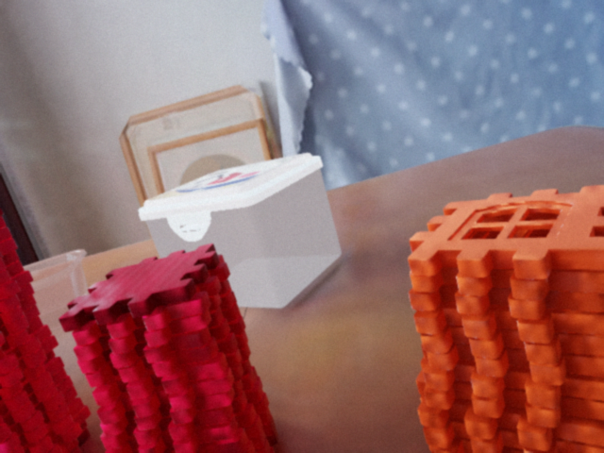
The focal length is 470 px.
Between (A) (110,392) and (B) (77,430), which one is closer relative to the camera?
(A) (110,392)

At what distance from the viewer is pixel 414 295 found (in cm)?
13.6

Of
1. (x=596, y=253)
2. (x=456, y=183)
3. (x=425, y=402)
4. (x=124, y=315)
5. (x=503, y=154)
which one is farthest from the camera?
(x=503, y=154)

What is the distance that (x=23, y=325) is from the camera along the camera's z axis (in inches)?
8.69

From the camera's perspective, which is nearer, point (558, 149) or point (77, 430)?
point (77, 430)

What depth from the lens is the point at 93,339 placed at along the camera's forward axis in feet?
0.549

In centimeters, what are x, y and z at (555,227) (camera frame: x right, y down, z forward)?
(6.8, 0.0, 12.6)

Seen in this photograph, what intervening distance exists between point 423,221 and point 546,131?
33.0cm

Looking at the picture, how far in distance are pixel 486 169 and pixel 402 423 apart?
0.413 metres

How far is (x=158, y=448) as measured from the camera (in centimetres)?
17.0

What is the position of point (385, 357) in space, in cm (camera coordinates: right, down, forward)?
(4.3, 6.7, 24.3)

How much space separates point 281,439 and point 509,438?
0.346ft

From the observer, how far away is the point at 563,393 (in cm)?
12.2

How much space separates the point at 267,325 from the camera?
31.7 cm

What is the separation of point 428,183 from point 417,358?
1.148 feet

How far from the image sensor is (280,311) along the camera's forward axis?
0.331 meters

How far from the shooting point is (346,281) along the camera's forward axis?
1.144ft
